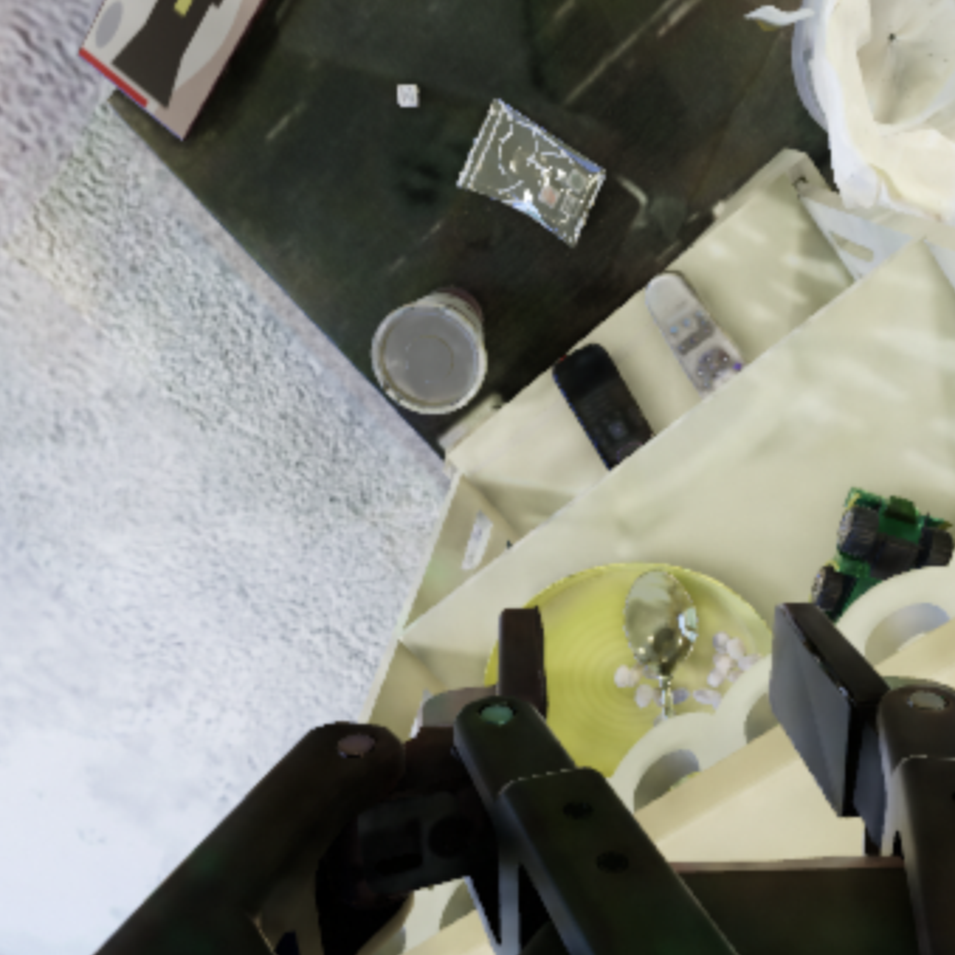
How do the silver utensil and the black remote at pixel x=595, y=401 compare, which is closer to the camera?
Answer:
It looks like the silver utensil is nearer.
Test: the plastic cup width greater than 5.5cm? (yes/no)
Answer:
Yes
